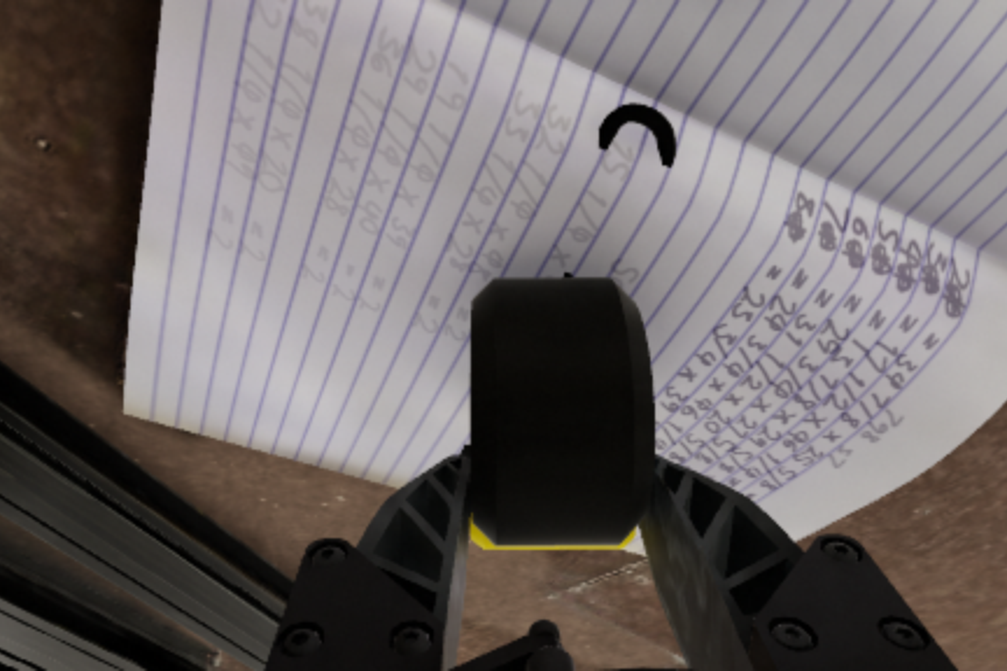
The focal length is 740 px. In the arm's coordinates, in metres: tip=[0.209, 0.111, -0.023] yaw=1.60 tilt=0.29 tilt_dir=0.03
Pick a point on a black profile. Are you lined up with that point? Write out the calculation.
Black profile: pixel (94, 504)
Where the gripper would land: (543, 371)
Error right in the image ≈ -0.142 m
Error up in the image ≈ -0.066 m
Image right, in the arm's axes = (cos(yaw), sin(yaw)) = (cos(1.60), sin(1.60)) = (-0.029, 1.000)
Image up, in the arm's axes = (-sin(yaw), cos(yaw)) = (-1.000, -0.029)
Move = error right × image right + error up × image up = -0.142 × (-0.029, 1.000) + (-0.066) × (-1.000, -0.029) = (0.070, -0.140) m
Goal = tip + move = (0.209, 0.111) + (0.070, -0.140) = (0.279, -0.029) m
Distance to move = √(0.070² + (-0.140)²) = 0.157 m
Lined up (within 0.02 m)? 0.157 ≥ 0.02, so no
